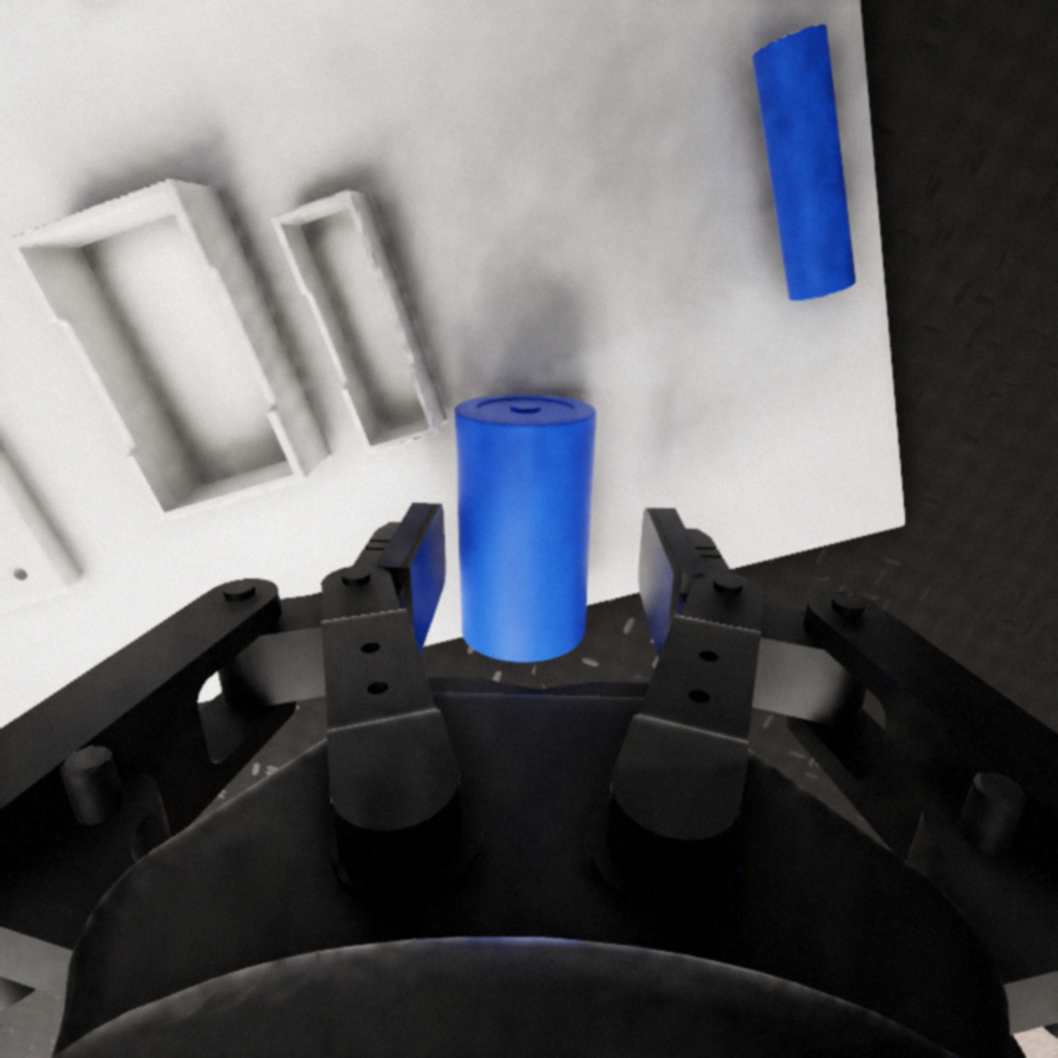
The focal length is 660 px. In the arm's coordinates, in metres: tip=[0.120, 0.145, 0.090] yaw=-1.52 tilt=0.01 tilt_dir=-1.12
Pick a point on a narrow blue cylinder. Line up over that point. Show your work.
Narrow blue cylinder: pixel (792, 102)
Where the gripper would land: (542, 513)
Gap right in the image: about 0.048 m
Gap up in the image: about 0.093 m
Image right, in the arm's axes = (cos(yaw), sin(yaw)) = (cos(-1.52), sin(-1.52)) = (0.051, -0.999)
Image up, in the arm's axes = (-sin(yaw), cos(yaw)) = (0.999, 0.051)
Move = gap right * image right + gap up * image up = 0.048 * (0.051, -0.999) + 0.093 * (0.999, 0.051) = (0.095, -0.043) m
New position = tip + move = (0.120, 0.145) + (0.095, -0.043) = (0.215, 0.102) m
Distance to move = sqrt(0.095^2 + (-0.043)^2) = 0.104 m
Lined up already (within 0.02 m)? 0.104 >= 0.02, so no
